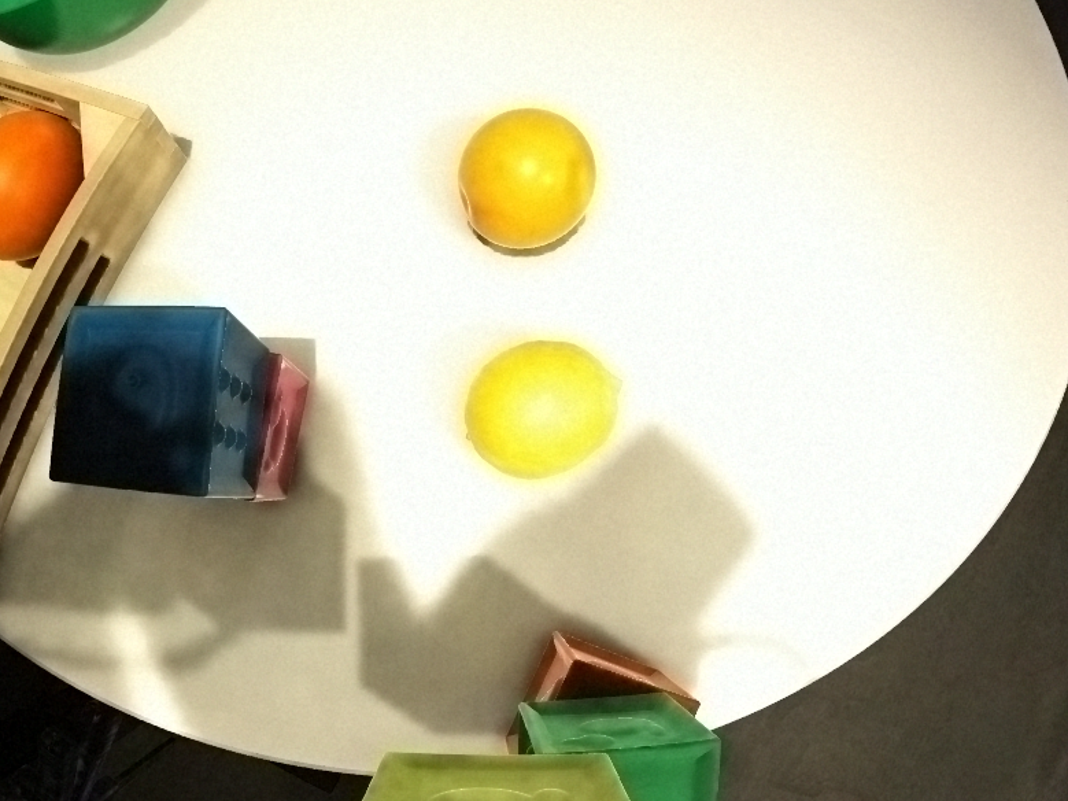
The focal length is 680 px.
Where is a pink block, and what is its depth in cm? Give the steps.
Pixel: (287, 409)
Opposite edges: (261, 500), (292, 365)
Span in the image = sqrt((292 - 261)^2 + (500 - 365)^2) = 139 px
Actual span: about 5.3 cm
Distance from the camera = focal length * actual span / span in the image = 680 * 5.3 / 139 = 25.9 cm
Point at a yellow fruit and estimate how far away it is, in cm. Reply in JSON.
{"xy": [507, 158], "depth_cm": 24.7}
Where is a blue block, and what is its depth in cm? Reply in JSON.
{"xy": [191, 392], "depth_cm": 18.3}
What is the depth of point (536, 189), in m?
0.25
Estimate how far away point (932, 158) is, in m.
0.31
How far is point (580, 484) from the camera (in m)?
0.29
